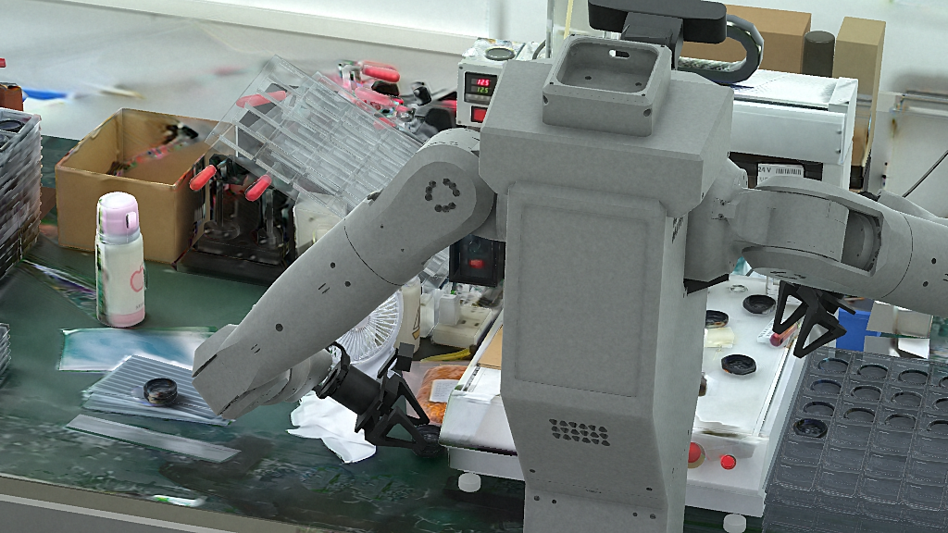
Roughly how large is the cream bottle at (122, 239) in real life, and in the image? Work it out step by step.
Actual size ≈ 22.0 cm
Opposite edges: (122, 192), (122, 326)
Size in pixels = 326 - 192 = 134 px
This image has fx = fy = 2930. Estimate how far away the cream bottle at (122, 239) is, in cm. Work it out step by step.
Depth = focal length * actual size / size in pixels = 2930 * 22.0 / 134 = 481.0 cm
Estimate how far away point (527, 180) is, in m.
3.363
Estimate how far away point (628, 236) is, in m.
3.352
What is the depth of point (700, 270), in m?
3.543
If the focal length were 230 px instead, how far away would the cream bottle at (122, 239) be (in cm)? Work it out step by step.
Depth = focal length * actual size / size in pixels = 230 * 22.0 / 134 = 37.8 cm
